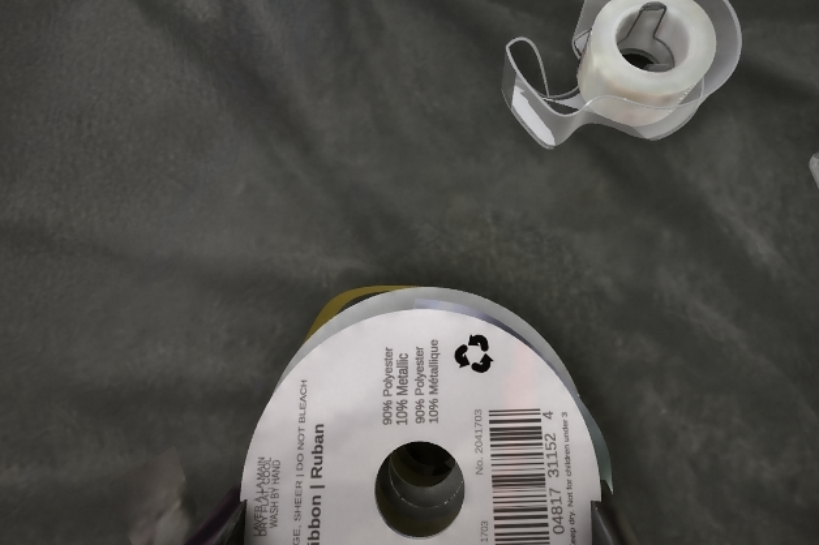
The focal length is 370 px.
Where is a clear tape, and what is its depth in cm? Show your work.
Pixel: (644, 13)
Edges: (584, 0), (669, 134)
Size in the image = √((669 - 584)² + (134 - 0)²) = 159 px
True size ≈ 6.0 cm
Distance from the camera = focal length × true size / size in the image = 370 × 6.0 / 159 = 14.0 cm
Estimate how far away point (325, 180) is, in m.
0.150
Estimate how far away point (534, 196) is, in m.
0.147
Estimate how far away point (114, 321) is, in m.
0.144
